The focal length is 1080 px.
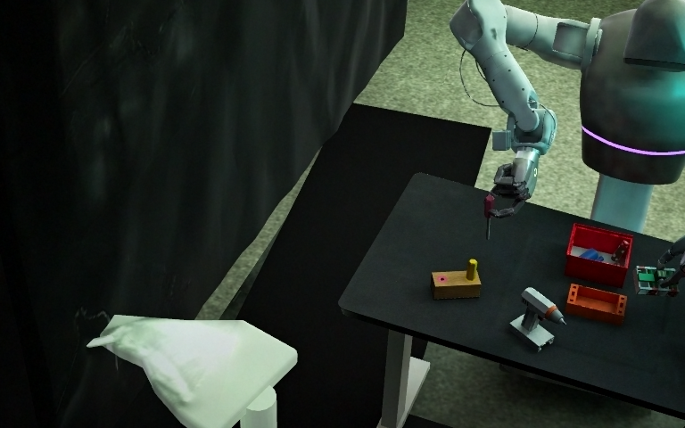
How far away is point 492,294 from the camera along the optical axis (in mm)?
2738

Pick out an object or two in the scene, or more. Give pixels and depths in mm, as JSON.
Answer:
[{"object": "case", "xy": [614, 314], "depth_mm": 2649}, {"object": "tool block", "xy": [466, 287], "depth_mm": 2697}, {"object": "drill", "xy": [529, 335], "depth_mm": 2601}]

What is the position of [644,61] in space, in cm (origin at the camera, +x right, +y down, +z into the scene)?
(71.4, -36.0, 255.5)

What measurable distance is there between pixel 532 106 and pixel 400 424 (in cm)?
118.7

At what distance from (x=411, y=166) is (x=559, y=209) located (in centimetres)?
61.5

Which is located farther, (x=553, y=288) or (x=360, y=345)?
(x=360, y=345)

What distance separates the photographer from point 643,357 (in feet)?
8.491

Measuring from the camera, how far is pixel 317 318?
368.7 centimetres

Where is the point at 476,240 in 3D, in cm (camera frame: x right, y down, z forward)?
(36.0, 7.1, 289.9)

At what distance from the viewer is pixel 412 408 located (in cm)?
340.3

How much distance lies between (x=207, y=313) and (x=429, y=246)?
1109 millimetres

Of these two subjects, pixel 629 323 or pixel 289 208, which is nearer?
pixel 629 323

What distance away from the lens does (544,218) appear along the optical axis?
9.771 ft

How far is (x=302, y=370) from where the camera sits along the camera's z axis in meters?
3.503

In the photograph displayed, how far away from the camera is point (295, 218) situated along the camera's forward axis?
161.26 inches

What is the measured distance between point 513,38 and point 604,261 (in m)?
0.637

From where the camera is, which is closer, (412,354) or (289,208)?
(412,354)

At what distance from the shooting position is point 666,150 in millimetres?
2713
